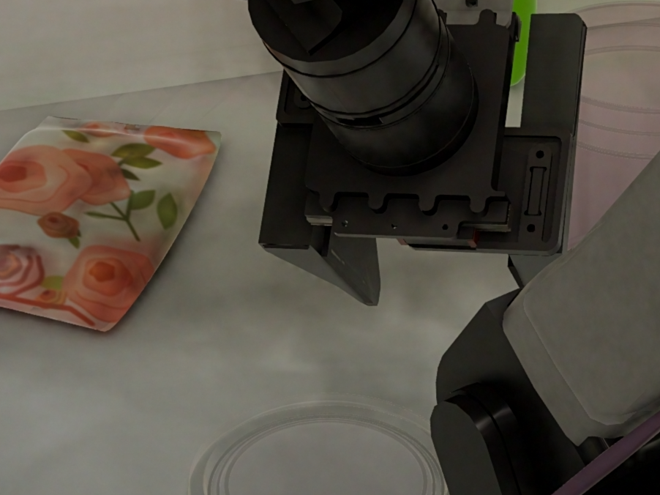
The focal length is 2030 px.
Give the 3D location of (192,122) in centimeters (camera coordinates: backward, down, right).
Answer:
(-109.4, -6.7, -7.4)

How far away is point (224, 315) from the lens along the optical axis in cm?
93.9

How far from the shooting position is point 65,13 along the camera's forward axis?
3.605 ft

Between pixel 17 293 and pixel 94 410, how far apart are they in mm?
91

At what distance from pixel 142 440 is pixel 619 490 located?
257 mm

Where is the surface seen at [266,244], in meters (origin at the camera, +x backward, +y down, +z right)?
(-0.805, -0.001, -0.025)

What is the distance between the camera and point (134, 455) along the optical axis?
2.800ft

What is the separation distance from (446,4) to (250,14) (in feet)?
0.41

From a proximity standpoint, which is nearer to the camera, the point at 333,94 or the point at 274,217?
the point at 333,94

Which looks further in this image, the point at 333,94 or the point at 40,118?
the point at 40,118

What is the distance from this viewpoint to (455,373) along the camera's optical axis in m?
0.66

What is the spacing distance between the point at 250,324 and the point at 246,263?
51 millimetres

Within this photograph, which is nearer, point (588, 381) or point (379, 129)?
point (588, 381)

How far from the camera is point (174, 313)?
3.089ft

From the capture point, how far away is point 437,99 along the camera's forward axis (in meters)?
0.73

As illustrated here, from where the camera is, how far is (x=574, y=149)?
2.572 ft

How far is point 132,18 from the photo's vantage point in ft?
3.65
